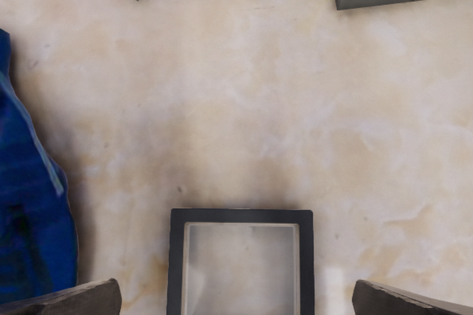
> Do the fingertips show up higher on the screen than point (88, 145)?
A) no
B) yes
A) no
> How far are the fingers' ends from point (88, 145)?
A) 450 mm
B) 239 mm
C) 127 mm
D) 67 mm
C) 127 mm
